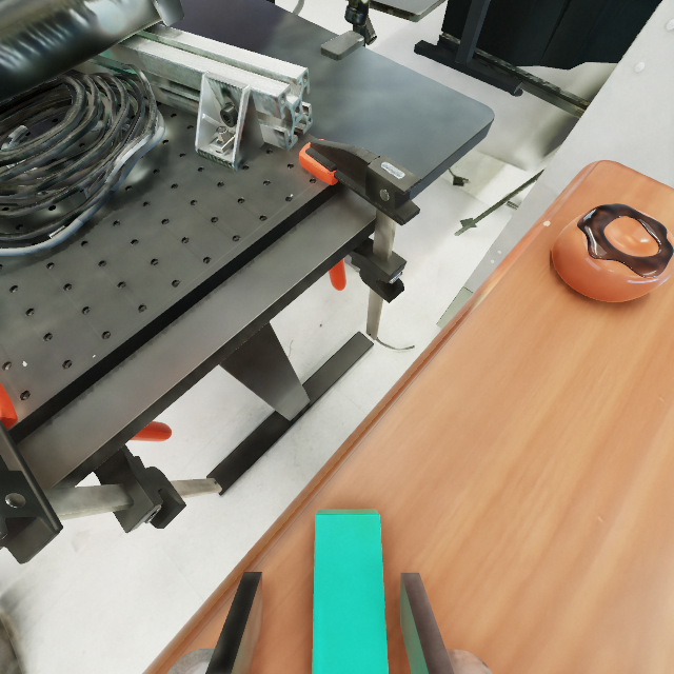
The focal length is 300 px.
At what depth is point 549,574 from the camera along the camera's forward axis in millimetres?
131

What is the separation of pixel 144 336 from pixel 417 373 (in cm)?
17.0

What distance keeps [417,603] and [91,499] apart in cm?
18.2

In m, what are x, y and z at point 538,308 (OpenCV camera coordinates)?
(0.124, -0.018, 0.182)

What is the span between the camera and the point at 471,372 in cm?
16.7

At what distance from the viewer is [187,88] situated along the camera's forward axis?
257mm

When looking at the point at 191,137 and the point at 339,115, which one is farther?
the point at 339,115

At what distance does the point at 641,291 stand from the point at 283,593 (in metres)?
0.243

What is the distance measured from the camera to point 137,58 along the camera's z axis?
24.3 cm

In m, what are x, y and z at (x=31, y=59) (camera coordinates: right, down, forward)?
(-0.211, -0.192, 0.205)

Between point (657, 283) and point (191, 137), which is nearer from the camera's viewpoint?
point (657, 283)

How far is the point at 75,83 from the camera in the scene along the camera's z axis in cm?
21.9

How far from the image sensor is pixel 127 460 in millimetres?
215

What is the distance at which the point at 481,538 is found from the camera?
136 mm

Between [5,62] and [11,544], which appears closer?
[11,544]

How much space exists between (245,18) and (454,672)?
0.573 metres

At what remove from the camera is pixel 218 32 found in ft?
1.142
